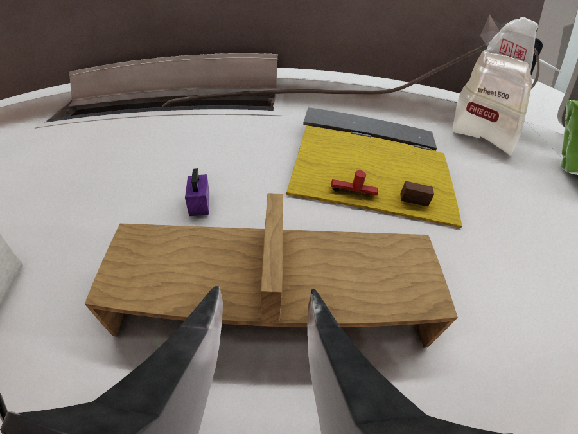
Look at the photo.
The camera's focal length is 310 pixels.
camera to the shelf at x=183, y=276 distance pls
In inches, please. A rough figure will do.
6 in.

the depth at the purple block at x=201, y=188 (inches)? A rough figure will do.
9 in.

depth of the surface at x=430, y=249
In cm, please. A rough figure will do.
17 cm.

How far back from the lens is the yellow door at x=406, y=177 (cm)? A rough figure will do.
27 cm.

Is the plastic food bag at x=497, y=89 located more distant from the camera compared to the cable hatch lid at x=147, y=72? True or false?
False.

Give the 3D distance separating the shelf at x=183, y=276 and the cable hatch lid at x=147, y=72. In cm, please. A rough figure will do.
42 cm.

